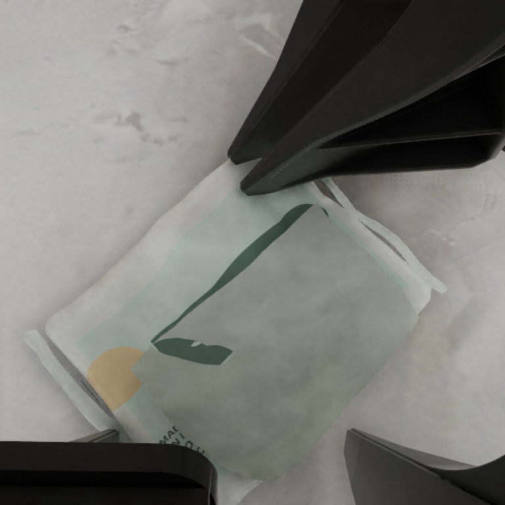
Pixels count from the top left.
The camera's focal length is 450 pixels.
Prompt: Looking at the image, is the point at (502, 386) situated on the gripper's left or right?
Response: Right

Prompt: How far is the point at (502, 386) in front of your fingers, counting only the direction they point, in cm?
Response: 2.9 centimeters

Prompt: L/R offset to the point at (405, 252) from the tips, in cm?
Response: Right: 5.9 centimeters

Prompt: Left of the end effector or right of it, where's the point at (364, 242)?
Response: Right

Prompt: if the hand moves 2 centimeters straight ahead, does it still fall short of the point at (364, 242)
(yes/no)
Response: Yes

